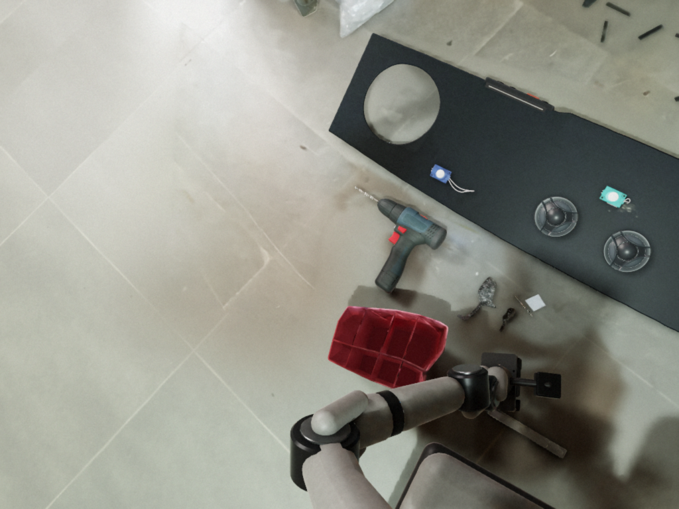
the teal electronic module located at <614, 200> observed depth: 107.3 cm
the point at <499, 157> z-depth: 115.7 cm
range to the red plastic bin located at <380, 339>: 116.1 cm
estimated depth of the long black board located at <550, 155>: 111.8 cm
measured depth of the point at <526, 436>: 105.1 cm
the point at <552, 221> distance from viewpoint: 111.4 cm
